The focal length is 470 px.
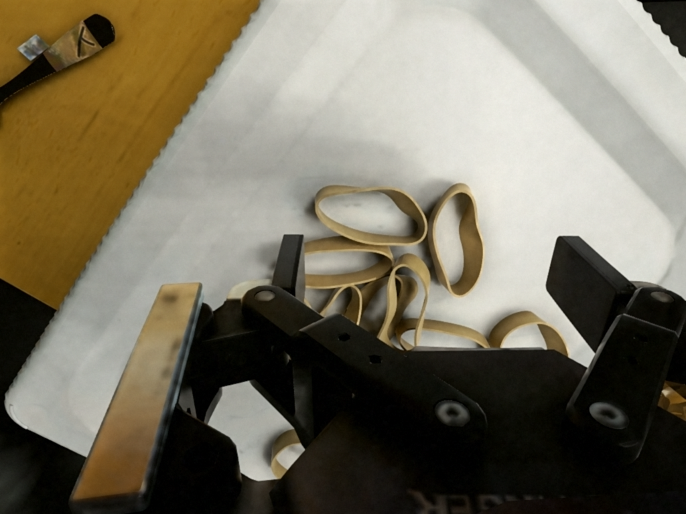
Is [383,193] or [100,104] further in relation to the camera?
[100,104]

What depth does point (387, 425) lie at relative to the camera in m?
0.084

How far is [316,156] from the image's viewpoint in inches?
8.11

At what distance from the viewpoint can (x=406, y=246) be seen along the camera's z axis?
0.226m

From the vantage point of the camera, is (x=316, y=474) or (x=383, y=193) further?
(x=383, y=193)

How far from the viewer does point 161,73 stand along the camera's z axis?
33.4cm

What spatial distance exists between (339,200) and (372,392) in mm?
141

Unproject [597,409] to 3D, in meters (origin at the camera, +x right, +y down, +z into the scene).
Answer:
(0.043, 0.026, 0.079)

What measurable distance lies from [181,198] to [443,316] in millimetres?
141

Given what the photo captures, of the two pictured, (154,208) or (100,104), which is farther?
(100,104)

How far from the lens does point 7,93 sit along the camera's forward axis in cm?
32.7

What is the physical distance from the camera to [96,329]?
24.2 cm

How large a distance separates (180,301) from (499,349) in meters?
0.073

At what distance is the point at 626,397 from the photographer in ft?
0.269

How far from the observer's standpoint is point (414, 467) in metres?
0.076

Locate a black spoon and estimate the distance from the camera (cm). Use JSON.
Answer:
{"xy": [78, 46], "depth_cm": 31.9}

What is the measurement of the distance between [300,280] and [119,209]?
0.965 feet

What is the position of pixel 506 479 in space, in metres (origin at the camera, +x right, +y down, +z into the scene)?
(0.026, 0.035, 0.074)

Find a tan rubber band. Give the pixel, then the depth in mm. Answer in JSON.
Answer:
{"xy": [369, 238], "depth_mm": 217}
